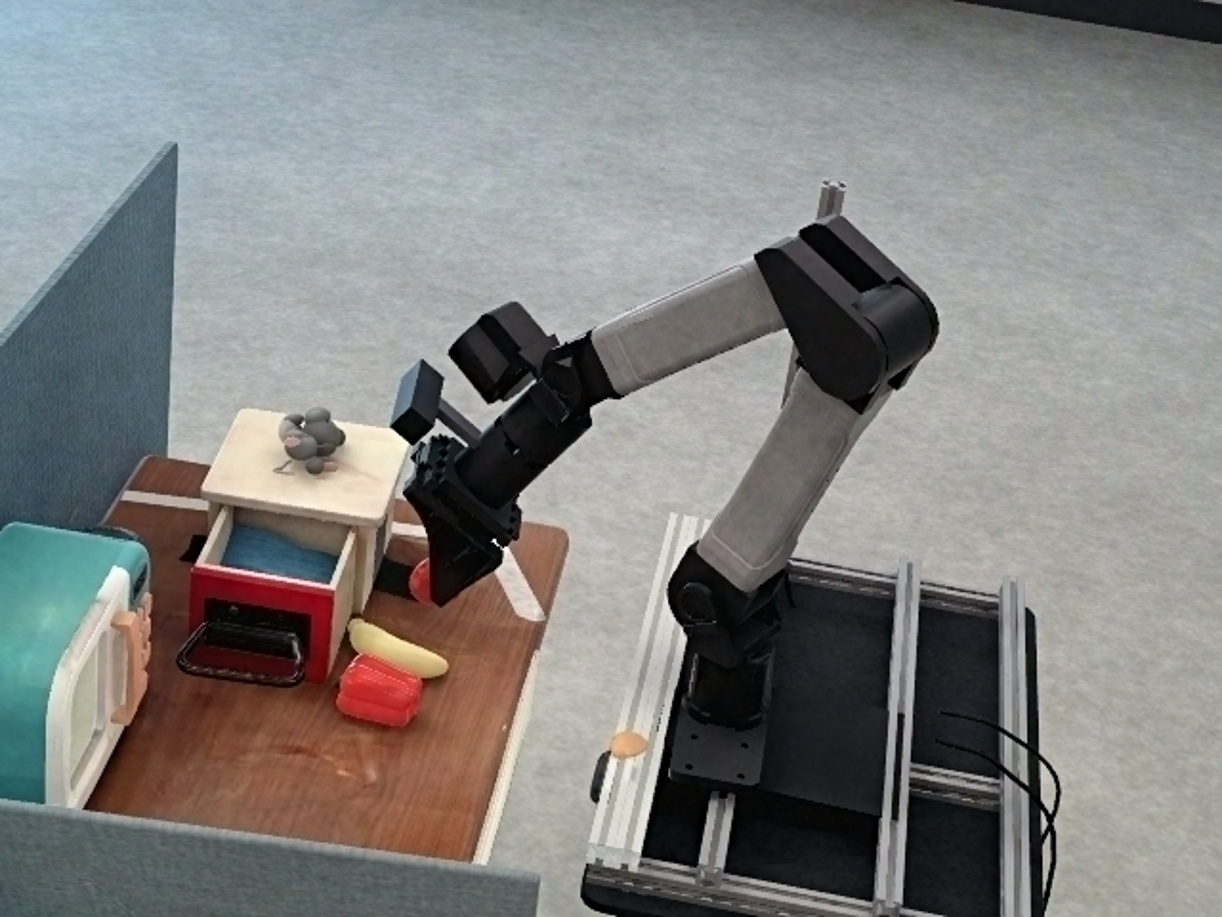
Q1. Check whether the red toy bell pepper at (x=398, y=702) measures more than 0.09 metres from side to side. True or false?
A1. false

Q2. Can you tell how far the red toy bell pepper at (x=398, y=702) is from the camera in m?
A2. 1.79 metres

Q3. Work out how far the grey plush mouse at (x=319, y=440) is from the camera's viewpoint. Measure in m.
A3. 1.93 metres

